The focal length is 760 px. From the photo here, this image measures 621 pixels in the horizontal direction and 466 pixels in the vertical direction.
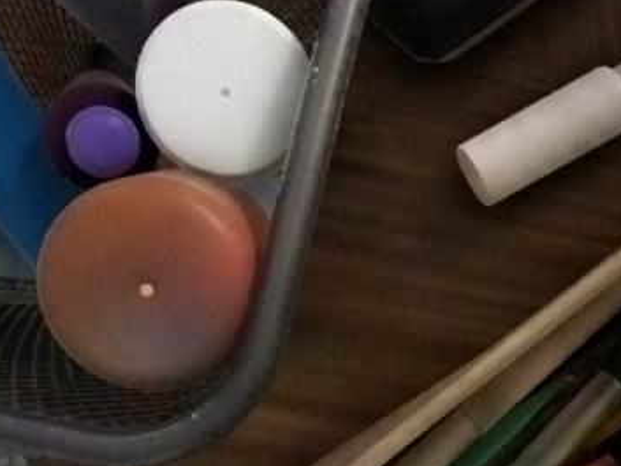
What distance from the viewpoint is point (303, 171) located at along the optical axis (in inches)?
3.69

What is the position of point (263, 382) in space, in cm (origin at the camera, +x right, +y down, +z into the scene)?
(-0.5, 1.8, 9.1)

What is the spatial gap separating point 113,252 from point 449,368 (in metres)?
0.12

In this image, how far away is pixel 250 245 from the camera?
96 mm

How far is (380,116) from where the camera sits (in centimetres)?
20.8

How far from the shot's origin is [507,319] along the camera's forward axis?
196 mm

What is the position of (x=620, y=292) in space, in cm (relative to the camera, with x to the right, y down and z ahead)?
(6.4, 1.2, 14.8)

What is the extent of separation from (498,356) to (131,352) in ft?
0.15

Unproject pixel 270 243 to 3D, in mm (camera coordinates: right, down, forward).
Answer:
(-4, 2, 93)

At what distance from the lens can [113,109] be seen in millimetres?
107

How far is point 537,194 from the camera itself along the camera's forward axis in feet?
0.66

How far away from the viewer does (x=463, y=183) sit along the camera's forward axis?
20.3cm

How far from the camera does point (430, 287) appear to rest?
199 mm

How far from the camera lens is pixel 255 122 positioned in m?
0.10
